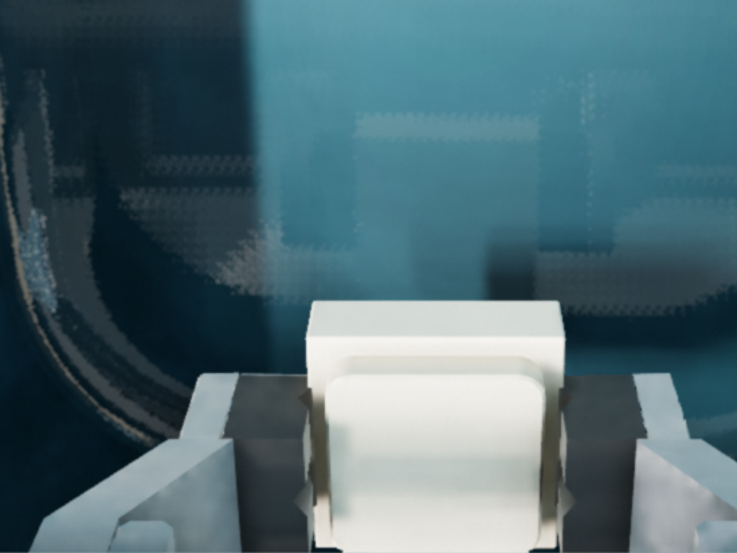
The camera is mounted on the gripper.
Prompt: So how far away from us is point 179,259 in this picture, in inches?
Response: Roughly 8.1 in.

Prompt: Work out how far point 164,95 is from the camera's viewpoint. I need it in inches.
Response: Roughly 7.6 in.

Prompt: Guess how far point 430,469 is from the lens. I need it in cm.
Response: Roughly 16.6 cm.

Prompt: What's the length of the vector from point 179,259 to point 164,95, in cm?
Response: Roughly 2.6 cm.

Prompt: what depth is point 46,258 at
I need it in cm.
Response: Roughly 20.5 cm.

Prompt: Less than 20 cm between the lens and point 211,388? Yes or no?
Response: Yes.

